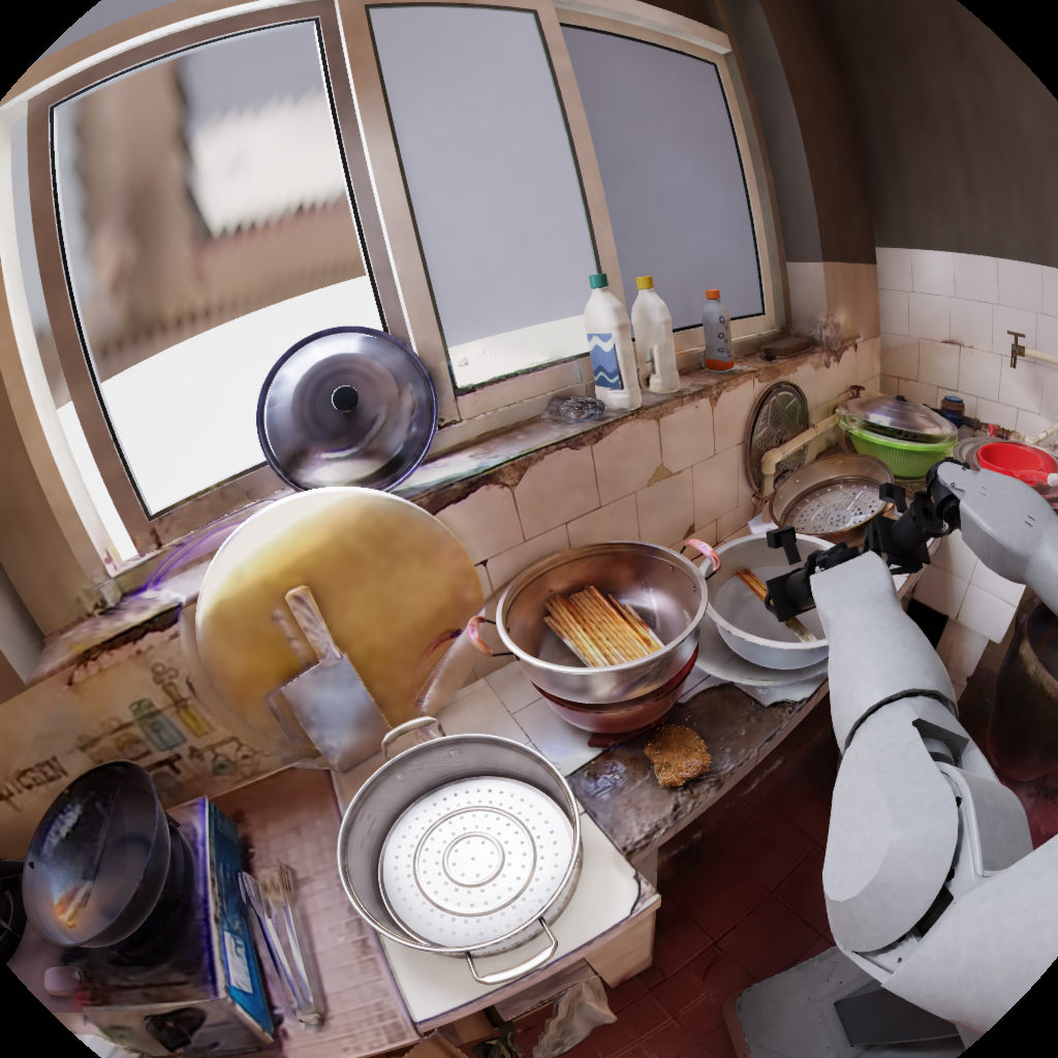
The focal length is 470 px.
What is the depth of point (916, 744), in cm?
18.1
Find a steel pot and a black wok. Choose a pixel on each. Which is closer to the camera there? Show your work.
Steel pot: at (672, 599), depth ≈ 71.1 cm
Black wok: at (110, 849), depth ≈ 35.5 cm
Comparison: 35.5 < 71.1
Answer: black wok
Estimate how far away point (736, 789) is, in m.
1.171
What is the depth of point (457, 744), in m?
0.586
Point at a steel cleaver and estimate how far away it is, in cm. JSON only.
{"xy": [340, 716], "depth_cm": 62.6}
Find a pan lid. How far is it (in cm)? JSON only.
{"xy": [380, 424], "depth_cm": 62.5}
